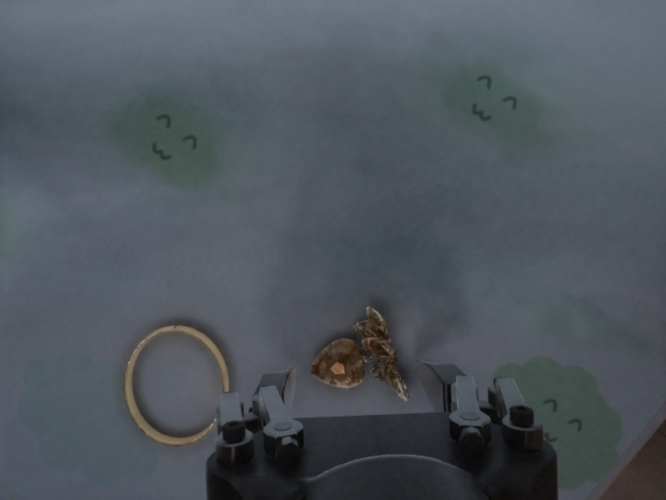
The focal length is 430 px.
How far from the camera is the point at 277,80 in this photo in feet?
0.77

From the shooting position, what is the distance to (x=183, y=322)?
237 millimetres

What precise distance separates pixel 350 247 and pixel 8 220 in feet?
0.62

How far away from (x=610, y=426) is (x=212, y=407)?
0.22 meters

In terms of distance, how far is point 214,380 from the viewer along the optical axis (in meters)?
0.24

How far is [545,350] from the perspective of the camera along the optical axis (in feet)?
0.78

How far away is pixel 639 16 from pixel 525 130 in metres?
0.09

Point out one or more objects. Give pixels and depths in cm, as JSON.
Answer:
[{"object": "amber gem pendant", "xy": [340, 359], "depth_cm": 22.6}, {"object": "gold bangle", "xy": [163, 439], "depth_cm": 23.4}]

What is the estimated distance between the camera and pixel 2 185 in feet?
0.77

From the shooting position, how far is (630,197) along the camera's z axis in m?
0.24

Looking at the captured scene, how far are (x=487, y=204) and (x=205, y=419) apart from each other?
0.20 metres

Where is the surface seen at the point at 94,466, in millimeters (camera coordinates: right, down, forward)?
(-133, 121, 240)

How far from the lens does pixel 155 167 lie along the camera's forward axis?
23.5cm

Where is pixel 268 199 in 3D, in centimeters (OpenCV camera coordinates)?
(-3.5, -2.8, 23.6)

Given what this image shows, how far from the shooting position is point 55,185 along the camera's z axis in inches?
9.25
